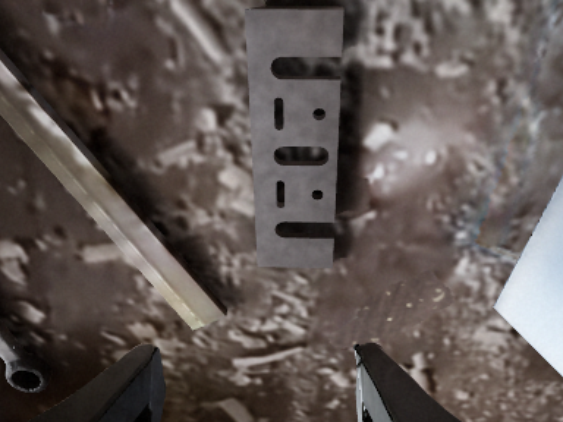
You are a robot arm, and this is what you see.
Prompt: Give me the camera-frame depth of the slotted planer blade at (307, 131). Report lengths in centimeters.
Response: 15.9 cm.

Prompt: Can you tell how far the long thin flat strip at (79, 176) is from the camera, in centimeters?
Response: 17.0 cm.

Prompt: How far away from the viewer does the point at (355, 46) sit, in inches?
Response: 5.9 in.

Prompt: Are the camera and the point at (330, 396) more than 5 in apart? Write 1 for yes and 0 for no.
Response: 1

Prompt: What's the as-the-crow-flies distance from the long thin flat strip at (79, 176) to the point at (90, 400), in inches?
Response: 3.5 in.

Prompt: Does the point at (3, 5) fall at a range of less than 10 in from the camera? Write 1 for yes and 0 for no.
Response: 1

